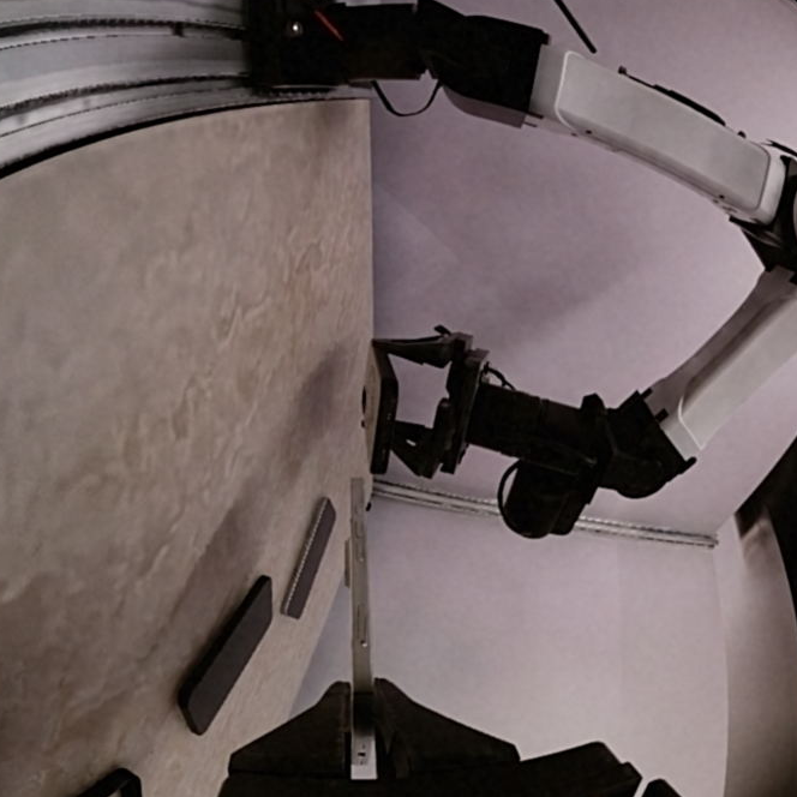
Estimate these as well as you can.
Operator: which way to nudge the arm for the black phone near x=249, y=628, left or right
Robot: left
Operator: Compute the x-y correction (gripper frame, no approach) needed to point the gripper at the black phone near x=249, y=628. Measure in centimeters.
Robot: left by 8.8 centimeters / down by 7.1 centimeters
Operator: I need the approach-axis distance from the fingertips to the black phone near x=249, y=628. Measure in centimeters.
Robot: approximately 19.2 centimeters
